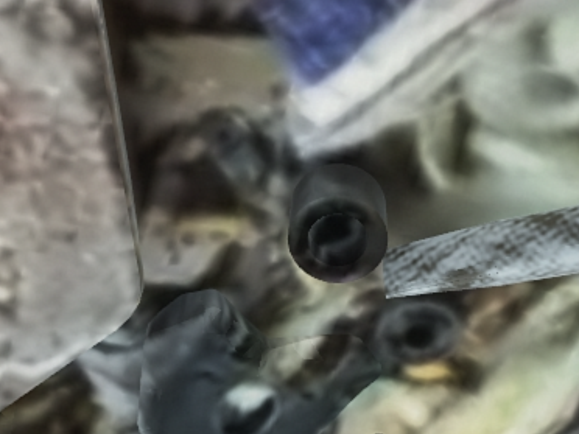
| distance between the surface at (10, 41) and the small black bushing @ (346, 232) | 4.1 inches |
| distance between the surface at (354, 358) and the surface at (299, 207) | 2.7 inches |
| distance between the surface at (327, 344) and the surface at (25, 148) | 5.1 inches |
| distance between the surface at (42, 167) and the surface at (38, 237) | 0.7 inches |
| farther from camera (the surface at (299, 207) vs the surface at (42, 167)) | the surface at (299, 207) |
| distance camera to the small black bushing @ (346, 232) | 11.3 inches |
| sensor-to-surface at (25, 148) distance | 9.1 inches |
